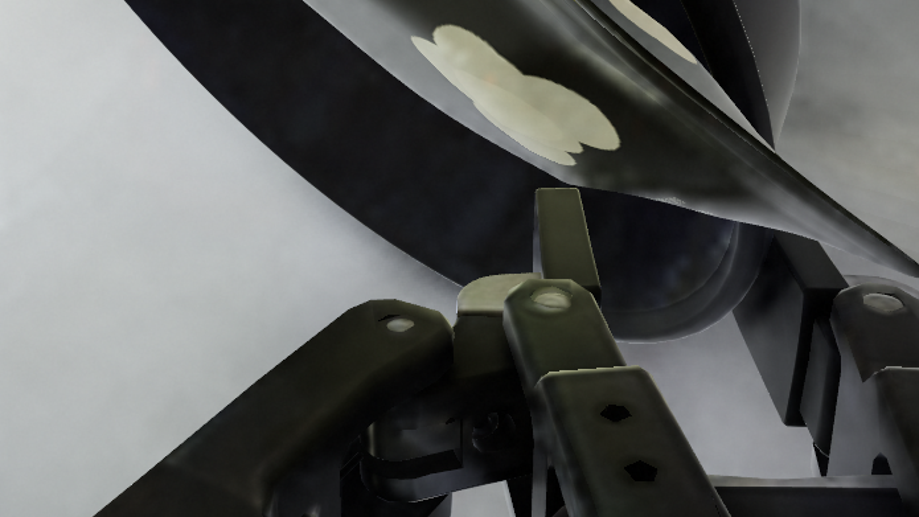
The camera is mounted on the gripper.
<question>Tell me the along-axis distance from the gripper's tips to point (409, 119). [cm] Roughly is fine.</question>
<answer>9 cm</answer>
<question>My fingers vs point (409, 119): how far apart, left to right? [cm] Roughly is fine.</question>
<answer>5 cm to the left</answer>
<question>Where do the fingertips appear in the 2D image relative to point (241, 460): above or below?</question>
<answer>Above</answer>
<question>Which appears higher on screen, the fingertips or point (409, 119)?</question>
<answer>Point (409, 119)</answer>
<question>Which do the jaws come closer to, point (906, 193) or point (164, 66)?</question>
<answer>Point (906, 193)</answer>
